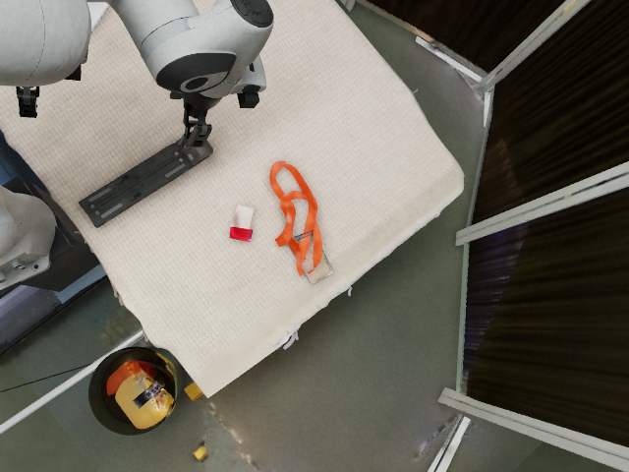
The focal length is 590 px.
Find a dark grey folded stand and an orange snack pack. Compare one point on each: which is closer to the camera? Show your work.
Dark grey folded stand: pixel (146, 178), depth ≈ 115.7 cm
Orange snack pack: pixel (129, 366), depth ≈ 157.3 cm
Compare the depths: 115.7 < 157.3
Closer to the camera: dark grey folded stand
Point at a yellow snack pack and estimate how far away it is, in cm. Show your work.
Pixel: (141, 396)
Edges: (126, 414), (160, 384)
Apparent size = sqrt((160 - 126)^2 + (414 - 384)^2) = 45 px
Actual size ≈ 11.4 cm
Depth = focal length * actual size / apparent size = 590 * 11.4 / 45 = 149.5 cm
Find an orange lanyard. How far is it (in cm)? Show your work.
Pixel: (317, 254)
Edges: (288, 164), (303, 275)
Apparent size = sqrt((303 - 288)^2 + (275 - 164)^2) = 112 px
Actual size ≈ 23.0 cm
Depth = focal length * actual size / apparent size = 590 * 23.0 / 112 = 121.2 cm
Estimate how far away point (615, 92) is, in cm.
127.0
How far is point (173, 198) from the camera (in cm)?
117.5
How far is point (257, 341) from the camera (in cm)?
115.6
